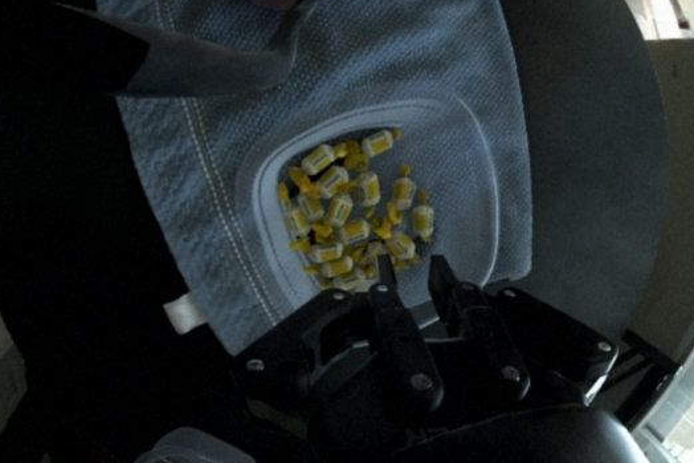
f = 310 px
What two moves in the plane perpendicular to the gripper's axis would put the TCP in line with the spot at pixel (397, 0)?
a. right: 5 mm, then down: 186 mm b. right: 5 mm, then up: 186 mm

b

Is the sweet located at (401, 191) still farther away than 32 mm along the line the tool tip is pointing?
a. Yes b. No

a

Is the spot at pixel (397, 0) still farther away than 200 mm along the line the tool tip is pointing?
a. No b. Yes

a

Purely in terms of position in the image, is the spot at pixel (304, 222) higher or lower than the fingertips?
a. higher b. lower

a

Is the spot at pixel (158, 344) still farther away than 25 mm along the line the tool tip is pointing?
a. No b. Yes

b

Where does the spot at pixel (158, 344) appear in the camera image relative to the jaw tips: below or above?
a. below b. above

a

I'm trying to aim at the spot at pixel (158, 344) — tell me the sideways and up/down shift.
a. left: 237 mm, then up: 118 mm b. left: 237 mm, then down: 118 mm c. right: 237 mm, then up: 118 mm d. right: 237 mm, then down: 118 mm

b

